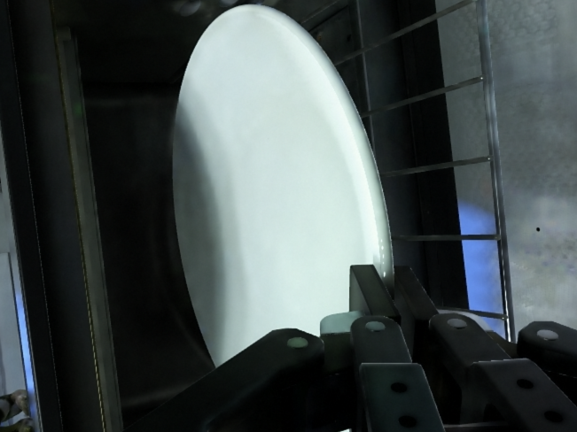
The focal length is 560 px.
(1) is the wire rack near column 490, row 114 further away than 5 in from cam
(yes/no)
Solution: yes
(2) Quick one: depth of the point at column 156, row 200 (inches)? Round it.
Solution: Its depth is about 18 in.
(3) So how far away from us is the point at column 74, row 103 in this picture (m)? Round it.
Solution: Somewhere near 0.31 m.
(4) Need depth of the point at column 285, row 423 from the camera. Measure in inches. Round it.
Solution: Estimated at 5 in.
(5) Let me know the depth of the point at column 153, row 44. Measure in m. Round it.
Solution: It's roughly 0.35 m from the lens.
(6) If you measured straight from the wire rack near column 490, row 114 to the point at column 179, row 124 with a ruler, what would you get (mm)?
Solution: About 161 mm.
